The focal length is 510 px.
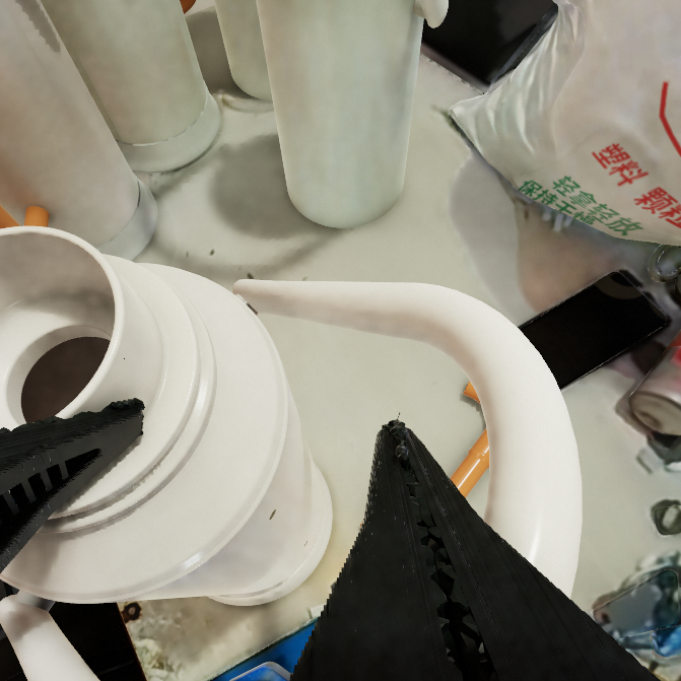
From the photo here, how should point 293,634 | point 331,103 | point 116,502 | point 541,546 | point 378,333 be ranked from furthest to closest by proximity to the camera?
point 331,103 → point 293,634 → point 378,333 → point 116,502 → point 541,546

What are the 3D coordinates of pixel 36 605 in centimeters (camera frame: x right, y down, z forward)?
(-13.2, 11.5, 20.7)

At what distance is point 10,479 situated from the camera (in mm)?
115

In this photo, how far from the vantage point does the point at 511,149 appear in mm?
628

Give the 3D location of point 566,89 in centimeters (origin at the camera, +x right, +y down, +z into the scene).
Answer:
(19.9, -21.8, 48.8)

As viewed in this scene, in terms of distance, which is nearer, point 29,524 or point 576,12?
point 29,524

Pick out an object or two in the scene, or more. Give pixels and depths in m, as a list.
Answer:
- black phone (603, 315): 0.568 m

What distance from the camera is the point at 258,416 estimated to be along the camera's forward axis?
0.633 feet

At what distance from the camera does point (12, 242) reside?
0.160 m

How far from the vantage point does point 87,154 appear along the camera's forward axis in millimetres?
514

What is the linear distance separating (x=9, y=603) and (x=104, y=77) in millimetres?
551

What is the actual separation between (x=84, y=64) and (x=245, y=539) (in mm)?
567

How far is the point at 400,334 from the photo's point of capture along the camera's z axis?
0.185 metres

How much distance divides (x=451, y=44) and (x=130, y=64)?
0.424m

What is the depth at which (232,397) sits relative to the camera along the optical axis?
0.611 ft

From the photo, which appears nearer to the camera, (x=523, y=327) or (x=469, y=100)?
(x=523, y=327)

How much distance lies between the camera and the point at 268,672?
0.282 metres

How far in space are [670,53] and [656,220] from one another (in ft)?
0.548
